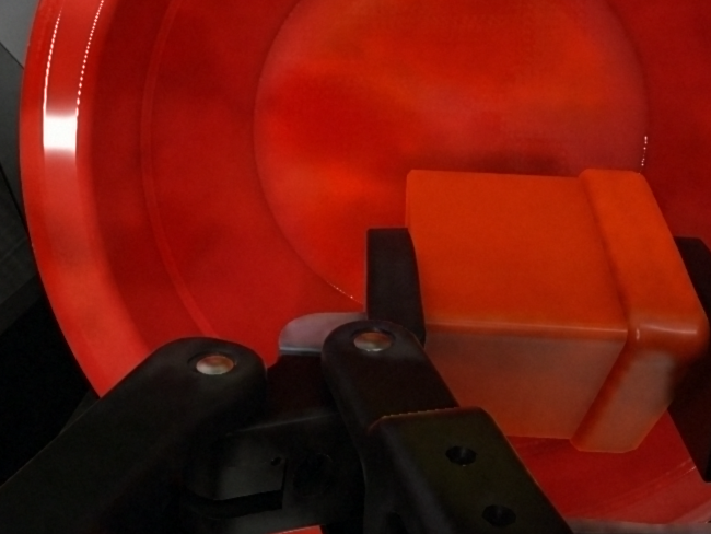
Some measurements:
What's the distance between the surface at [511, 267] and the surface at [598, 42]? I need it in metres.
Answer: About 0.110 metres.
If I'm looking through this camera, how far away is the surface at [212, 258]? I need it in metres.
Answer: About 0.235 metres.
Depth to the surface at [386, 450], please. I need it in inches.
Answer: About 4.0 inches.
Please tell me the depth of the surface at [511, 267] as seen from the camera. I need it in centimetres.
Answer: About 15.6 centimetres.
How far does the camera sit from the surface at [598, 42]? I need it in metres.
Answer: About 0.247 metres.
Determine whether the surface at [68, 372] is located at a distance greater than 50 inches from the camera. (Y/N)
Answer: N.
